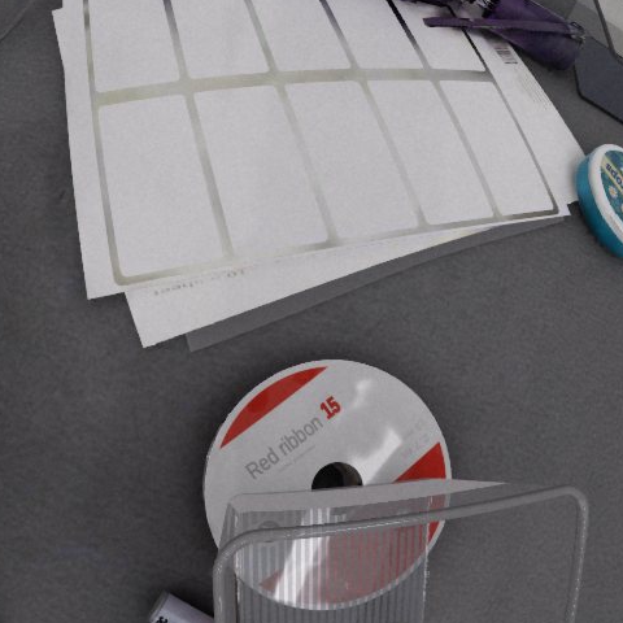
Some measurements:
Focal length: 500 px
How far is the white label sheets at (x=195, y=138) located from the spot at (x=186, y=556), in m? Just the number.
=> 0.192
I'm checking: the white label sheets at (x=195, y=138) further than 0.4 meters from the camera? Yes or no?
=> no
What depth would a depth sensor at the camera report for the spot at (x=377, y=186), in m? Just the number.
=> 0.249
The spot at (x=201, y=563) is less than 0.3 meters from camera, true? Yes or no?
=> yes
Could you estimate how far the spot at (x=157, y=567) is from the camera, in m? Just the number.
=> 0.177
